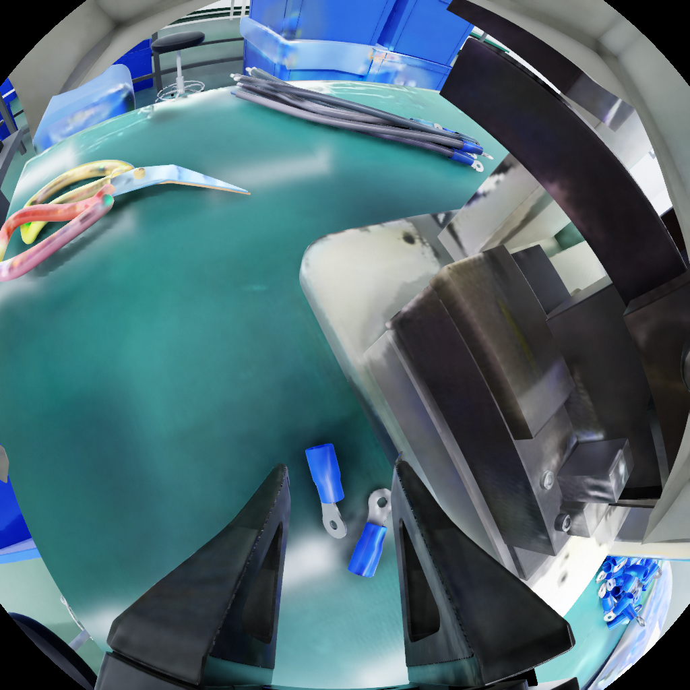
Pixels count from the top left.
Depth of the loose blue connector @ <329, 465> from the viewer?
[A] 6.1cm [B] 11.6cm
B
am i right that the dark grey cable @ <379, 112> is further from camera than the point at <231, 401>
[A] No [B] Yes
B
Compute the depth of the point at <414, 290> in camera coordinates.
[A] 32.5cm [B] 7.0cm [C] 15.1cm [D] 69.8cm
C
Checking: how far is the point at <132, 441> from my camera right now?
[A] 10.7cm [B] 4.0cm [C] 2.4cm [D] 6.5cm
A
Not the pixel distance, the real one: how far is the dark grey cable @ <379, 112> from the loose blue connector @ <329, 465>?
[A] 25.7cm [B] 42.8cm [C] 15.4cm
A
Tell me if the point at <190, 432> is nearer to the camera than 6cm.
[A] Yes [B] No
B
